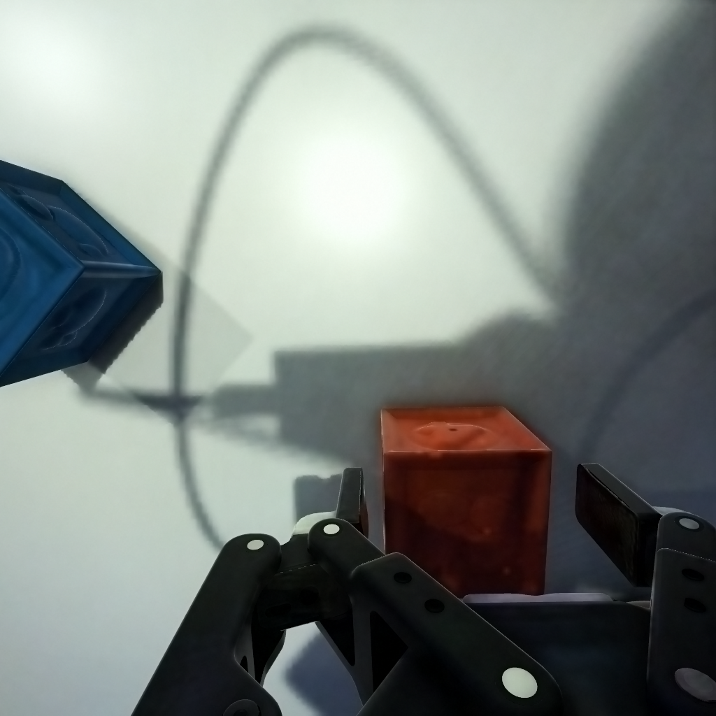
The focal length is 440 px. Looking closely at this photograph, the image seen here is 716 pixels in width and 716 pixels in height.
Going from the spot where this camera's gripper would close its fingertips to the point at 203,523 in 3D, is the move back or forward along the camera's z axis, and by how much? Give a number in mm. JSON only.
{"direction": "forward", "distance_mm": 41}

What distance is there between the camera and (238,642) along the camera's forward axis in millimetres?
82

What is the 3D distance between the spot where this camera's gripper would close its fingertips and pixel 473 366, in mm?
50

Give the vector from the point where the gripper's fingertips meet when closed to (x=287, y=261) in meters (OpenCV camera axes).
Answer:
(-0.070, -0.086, 0.021)

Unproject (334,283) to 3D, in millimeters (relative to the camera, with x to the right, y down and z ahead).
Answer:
(-10, -32, 188)

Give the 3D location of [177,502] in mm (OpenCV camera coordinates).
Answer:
(-84, 67, 206)

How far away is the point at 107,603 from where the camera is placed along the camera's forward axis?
215mm

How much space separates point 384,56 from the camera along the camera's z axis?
6.82 inches

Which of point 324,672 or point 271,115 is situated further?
point 324,672

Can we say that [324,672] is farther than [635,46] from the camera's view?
Yes

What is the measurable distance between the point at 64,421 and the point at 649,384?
261mm

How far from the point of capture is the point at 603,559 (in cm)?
20.5

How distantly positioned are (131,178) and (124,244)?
0.090 feet

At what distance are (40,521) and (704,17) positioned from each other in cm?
35.3

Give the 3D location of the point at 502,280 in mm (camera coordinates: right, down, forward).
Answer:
(61, -33, 186)

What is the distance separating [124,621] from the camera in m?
0.217

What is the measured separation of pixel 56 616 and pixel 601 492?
9.94 inches

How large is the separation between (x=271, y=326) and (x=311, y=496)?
8.0 centimetres

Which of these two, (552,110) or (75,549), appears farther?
(75,549)

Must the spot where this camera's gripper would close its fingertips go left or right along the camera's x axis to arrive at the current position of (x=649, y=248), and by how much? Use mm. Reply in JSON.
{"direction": "right", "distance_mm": 81}

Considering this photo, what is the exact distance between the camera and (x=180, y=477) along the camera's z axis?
20.4cm

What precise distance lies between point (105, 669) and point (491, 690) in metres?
0.241

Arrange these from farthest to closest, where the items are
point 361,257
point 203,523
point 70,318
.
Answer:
point 203,523 → point 361,257 → point 70,318

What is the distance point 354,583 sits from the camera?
0.092 m

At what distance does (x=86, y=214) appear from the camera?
0.180 meters

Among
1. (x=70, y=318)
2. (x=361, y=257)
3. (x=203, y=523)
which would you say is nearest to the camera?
(x=70, y=318)

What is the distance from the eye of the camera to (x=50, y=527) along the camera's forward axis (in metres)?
0.210
